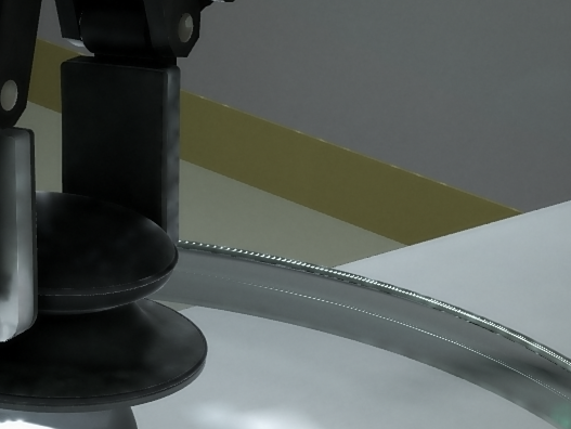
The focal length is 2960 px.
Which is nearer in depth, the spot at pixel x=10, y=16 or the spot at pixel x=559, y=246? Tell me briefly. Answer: The spot at pixel x=10, y=16 is the nearer one.
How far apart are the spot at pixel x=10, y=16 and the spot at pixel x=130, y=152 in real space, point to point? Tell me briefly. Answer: Roughly 62 mm in a straight line.
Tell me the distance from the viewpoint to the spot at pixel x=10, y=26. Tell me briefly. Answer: 486 mm.
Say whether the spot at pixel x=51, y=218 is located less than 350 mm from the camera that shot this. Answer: no
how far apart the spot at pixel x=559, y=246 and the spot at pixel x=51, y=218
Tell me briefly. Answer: They're about 665 mm apart.
